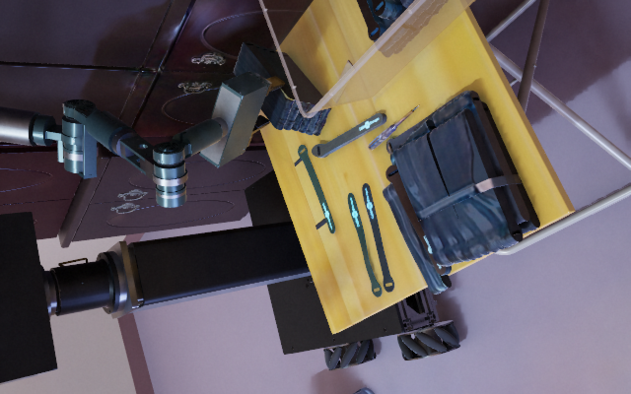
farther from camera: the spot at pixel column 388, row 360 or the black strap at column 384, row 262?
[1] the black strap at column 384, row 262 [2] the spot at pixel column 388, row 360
2
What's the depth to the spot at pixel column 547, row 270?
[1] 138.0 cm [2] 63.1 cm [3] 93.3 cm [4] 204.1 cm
1
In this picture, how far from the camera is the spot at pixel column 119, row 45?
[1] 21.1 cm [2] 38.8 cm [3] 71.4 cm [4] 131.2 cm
4
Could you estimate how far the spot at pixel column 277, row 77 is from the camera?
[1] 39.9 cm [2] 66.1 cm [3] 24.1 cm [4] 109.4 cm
4
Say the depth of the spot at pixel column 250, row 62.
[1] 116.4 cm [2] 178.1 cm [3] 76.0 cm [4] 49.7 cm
1
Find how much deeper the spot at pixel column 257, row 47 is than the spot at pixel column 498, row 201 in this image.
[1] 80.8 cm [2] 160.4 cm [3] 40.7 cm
3
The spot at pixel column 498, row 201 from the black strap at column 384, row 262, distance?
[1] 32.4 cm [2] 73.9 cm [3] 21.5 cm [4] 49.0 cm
1
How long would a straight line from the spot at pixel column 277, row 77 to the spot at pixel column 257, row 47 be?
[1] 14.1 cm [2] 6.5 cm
1
